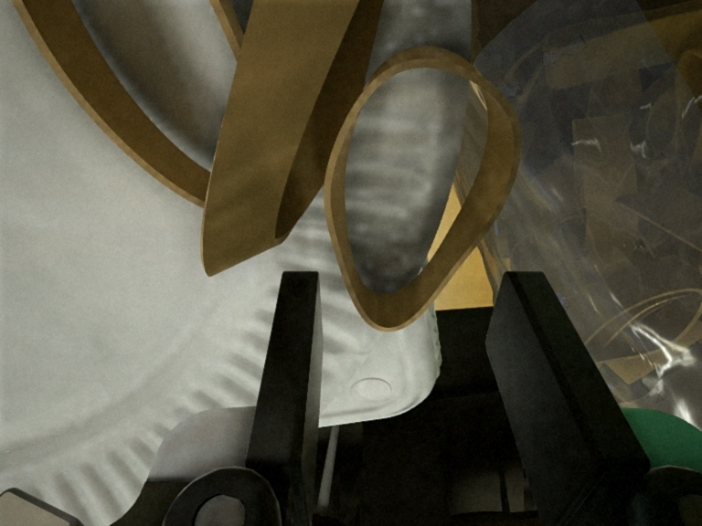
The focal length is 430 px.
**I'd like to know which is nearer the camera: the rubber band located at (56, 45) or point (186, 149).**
The rubber band located at (56, 45)

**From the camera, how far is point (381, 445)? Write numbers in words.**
Four hundred forty-eight millimetres

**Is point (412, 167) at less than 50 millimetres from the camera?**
No

